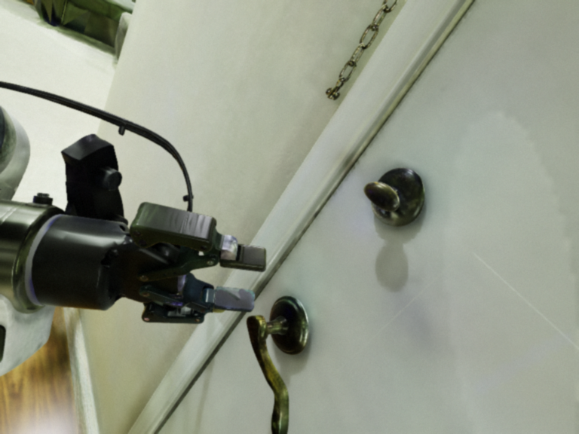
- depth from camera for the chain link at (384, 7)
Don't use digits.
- Thirty-two centimetres.
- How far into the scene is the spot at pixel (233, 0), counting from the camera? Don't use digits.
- Fifty-four centimetres.
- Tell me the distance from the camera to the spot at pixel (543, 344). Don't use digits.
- Twenty-three centimetres.
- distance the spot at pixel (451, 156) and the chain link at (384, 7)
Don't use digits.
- Sixteen centimetres.
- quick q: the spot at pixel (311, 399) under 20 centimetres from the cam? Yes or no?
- No.
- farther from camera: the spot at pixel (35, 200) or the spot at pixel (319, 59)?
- The spot at pixel (319, 59).
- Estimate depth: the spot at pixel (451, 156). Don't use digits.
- Twenty-eight centimetres.
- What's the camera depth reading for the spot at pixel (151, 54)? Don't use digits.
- Seventy-nine centimetres.
